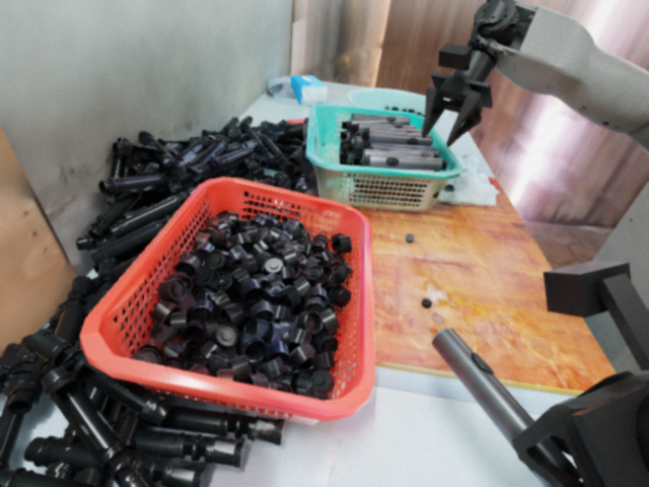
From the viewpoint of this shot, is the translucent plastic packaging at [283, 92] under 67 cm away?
No

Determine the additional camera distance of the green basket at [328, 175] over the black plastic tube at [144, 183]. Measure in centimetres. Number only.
13.4

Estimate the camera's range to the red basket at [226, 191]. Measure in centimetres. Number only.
54.5

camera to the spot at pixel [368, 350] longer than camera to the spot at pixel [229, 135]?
No

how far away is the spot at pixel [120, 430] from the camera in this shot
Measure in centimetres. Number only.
32.2

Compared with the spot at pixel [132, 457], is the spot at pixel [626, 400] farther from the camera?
No

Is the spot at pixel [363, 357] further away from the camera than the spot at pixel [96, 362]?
Yes

